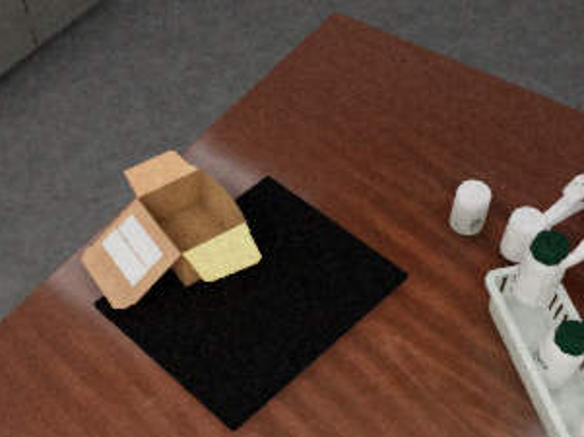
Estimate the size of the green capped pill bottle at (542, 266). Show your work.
Real size ≈ 8.4 cm
Edge pixels: (528, 304), (556, 231)
Size in the image = √((556 - 528)² + (304 - 231)²) = 78 px
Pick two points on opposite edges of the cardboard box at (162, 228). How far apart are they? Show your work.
Real size ≈ 19.5 cm
Edge pixels: (84, 263), (232, 198)
Size in the image = √((232 - 84)² + (263 - 198)²) = 162 px
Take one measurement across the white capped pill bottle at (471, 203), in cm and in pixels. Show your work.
Real size ≈ 6.8 cm
Edge pixels: (463, 234), (477, 181)
Size in the image = √((477 - 463)² + (234 - 181)²) = 55 px
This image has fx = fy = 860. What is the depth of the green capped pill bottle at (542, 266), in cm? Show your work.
Distance = focal length × real size / size in the image = 860 × 8.4 / 78 = 92.6 cm
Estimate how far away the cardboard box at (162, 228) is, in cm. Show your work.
Distance = focal length × real size / size in the image = 860 × 19.5 / 162 = 103.5 cm
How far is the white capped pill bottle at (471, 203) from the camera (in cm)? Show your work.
Distance = focal length × real size / size in the image = 860 × 6.8 / 55 = 106.3 cm
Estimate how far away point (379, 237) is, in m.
1.075
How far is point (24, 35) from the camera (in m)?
2.430
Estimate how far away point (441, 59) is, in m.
1.277
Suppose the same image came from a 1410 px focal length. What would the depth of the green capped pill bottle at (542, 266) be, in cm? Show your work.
Distance = focal length × real size / size in the image = 1410 × 8.4 / 78 = 151.8 cm
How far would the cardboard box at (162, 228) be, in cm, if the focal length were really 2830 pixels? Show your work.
Distance = focal length × real size / size in the image = 2830 × 19.5 / 162 = 340.6 cm
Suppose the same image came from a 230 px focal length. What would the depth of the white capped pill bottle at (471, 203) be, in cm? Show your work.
Distance = focal length × real size / size in the image = 230 × 6.8 / 55 = 28.4 cm
